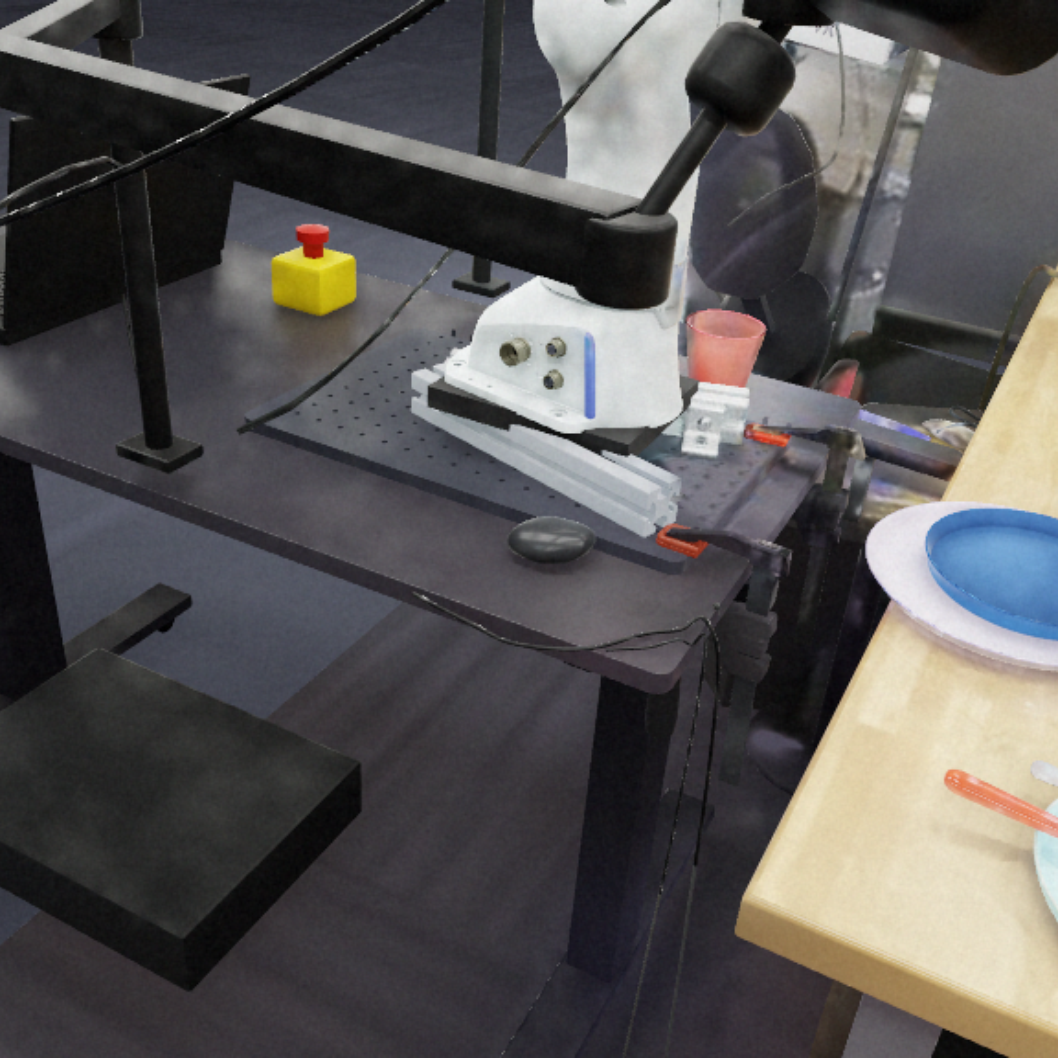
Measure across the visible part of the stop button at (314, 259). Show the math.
Real size ≈ 10.4 cm
Edge pixels: (314, 224), (314, 314)
Size in the image = 314 − 224 = 90 px
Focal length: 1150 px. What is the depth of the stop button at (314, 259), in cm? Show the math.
Depth = focal length × real size / size in the image = 1150 × 10.4 / 90 = 132.9 cm
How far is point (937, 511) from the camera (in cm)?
105.6
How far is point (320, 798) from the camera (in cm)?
155.9
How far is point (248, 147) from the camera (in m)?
0.388
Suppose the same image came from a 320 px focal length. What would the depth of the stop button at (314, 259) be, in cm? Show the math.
Depth = focal length × real size / size in the image = 320 × 10.4 / 90 = 37.0 cm
